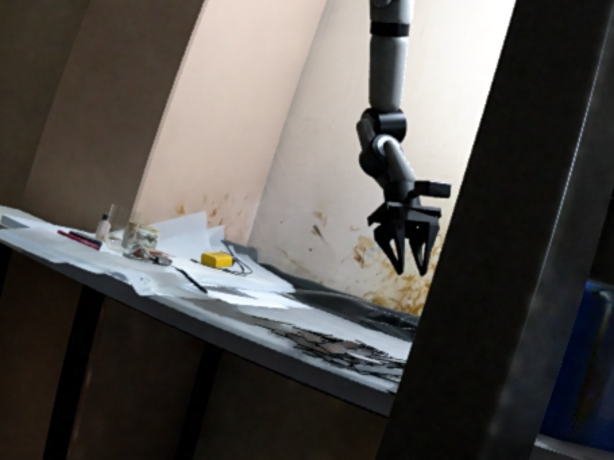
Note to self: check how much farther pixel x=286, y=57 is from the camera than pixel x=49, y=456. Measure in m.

Pixel x=286, y=57 is farther by 0.43 metres.

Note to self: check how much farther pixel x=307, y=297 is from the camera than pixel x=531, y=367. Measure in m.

Pixel x=307, y=297 is farther by 1.07 metres.

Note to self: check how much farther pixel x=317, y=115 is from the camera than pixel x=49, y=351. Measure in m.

Pixel x=317, y=115 is farther by 0.28 metres.

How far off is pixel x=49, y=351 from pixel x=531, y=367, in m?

1.25 metres

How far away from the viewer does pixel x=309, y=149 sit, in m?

Roughly 1.79 metres.

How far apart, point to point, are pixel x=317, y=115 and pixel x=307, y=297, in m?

Somewhere around 0.49 metres.

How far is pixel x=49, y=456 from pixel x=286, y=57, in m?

Around 1.12 metres, point to point.

